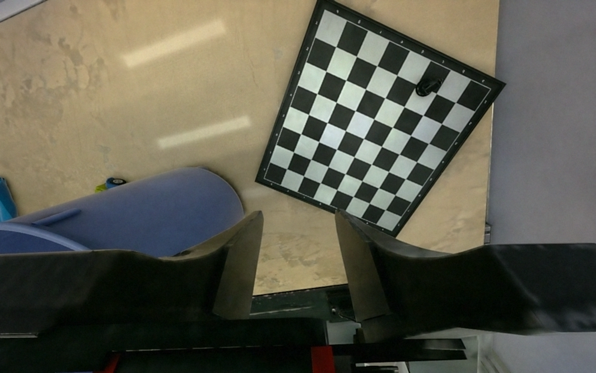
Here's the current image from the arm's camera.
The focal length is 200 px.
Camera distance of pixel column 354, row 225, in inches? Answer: 4.2in
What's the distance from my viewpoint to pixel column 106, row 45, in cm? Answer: 35.4cm
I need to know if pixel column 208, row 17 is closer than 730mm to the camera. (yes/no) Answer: yes
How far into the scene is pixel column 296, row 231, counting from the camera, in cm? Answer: 45.9cm
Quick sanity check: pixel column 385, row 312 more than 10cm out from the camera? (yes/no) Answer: no
